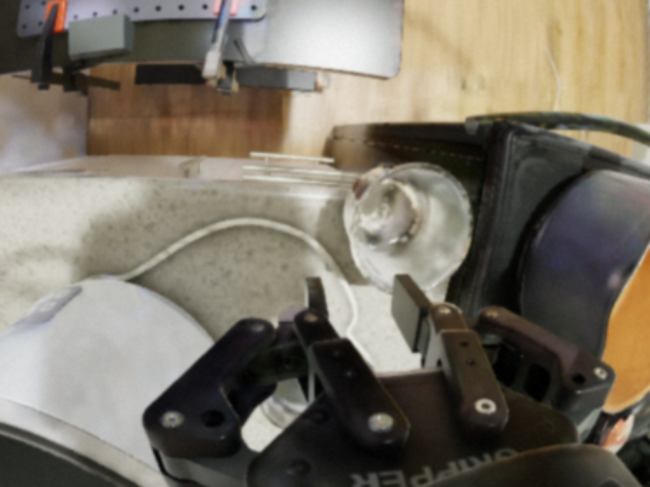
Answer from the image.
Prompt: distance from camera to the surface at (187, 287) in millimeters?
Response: 341 millimeters.

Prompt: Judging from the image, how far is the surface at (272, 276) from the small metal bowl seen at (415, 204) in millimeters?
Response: 158 millimeters.

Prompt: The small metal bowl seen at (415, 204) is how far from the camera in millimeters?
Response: 351 millimeters.

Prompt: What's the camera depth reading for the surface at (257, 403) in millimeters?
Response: 113 millimeters.

